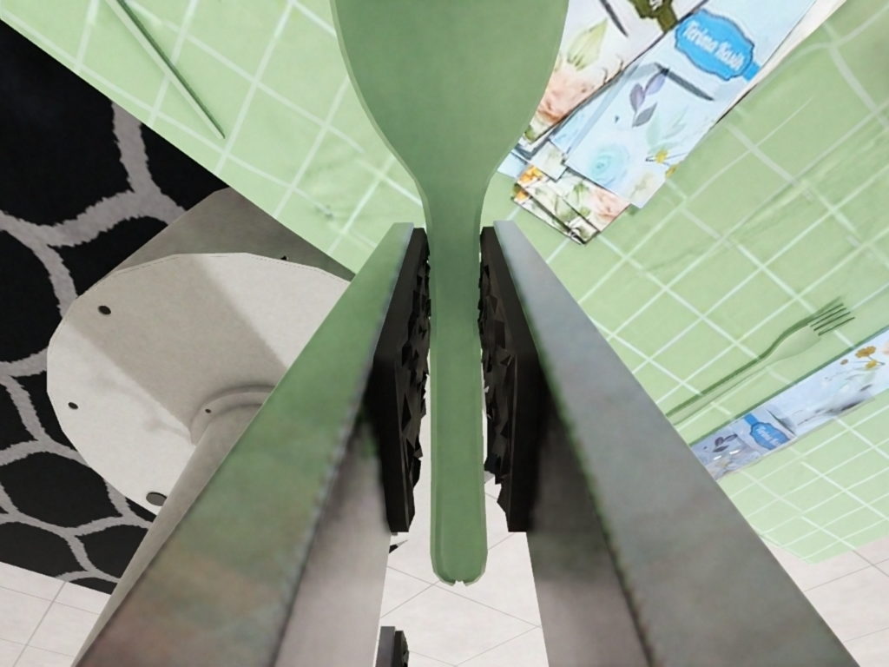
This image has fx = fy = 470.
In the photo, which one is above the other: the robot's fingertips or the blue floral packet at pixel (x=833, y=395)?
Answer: The robot's fingertips
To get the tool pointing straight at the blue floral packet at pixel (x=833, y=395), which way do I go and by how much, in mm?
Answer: Right: 298 mm / down: 171 mm
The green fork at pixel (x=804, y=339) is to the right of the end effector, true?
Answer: Yep
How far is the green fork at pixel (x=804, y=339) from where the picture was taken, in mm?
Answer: About 351 mm
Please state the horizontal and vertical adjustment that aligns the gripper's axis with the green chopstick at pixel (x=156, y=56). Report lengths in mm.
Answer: Left: 157 mm / up: 55 mm
